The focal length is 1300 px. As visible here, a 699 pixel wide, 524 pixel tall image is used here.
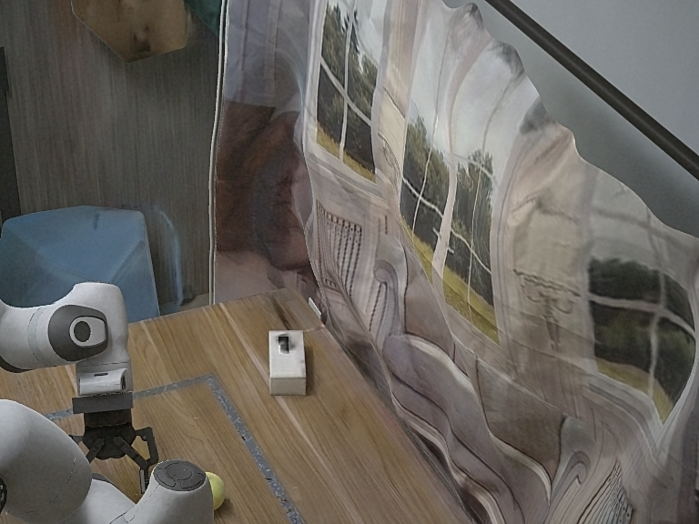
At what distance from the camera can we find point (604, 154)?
9.639 feet

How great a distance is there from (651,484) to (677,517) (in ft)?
0.169

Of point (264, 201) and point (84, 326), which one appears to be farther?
point (264, 201)

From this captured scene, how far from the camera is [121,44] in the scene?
3.364m

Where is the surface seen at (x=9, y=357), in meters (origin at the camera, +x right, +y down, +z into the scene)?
(-0.526, 0.148, 2.014)

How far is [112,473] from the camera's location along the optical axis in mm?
2257

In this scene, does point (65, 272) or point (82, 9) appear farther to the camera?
point (65, 272)

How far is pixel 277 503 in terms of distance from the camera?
2.214 metres

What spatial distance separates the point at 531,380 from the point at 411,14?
599 mm

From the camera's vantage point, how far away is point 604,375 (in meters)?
1.716

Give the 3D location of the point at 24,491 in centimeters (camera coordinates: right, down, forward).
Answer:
(-35.8, 25.3, 143.5)

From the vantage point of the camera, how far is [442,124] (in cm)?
192.2

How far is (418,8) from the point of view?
6.556 feet

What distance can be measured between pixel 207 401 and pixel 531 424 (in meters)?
0.723

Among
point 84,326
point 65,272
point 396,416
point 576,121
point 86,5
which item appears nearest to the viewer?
point 84,326

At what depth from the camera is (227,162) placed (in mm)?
2690

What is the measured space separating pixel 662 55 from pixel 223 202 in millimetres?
964

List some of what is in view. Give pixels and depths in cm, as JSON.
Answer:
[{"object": "white socket box", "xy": [292, 356], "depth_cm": 246.7}]
